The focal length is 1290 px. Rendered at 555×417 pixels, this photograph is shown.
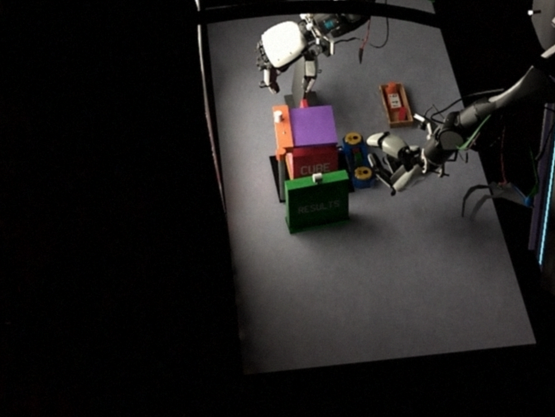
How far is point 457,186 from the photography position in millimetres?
2911

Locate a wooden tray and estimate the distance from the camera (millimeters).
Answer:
(393, 116), 3078 millimeters

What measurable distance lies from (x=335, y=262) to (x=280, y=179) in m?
0.230

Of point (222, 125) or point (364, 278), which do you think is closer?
point (364, 278)

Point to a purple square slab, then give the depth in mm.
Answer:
(306,129), 2849 mm

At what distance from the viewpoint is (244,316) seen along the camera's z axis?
2675mm

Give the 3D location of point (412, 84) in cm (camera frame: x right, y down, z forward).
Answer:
(32.9, -30.4, 316.2)

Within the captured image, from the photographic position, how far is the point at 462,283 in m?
2.712

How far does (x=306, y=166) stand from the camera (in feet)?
9.446

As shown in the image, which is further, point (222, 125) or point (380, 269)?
point (222, 125)

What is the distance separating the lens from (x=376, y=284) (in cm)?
272.0

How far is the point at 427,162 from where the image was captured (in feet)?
8.645

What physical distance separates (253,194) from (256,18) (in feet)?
2.107

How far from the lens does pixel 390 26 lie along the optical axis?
332.3 centimetres

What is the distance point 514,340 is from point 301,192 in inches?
21.43

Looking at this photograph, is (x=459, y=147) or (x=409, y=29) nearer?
(x=459, y=147)

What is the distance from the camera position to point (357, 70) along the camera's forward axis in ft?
10.521

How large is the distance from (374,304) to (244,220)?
370 mm

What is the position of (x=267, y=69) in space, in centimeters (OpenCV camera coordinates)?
(-2.0, -29.8, 277.1)
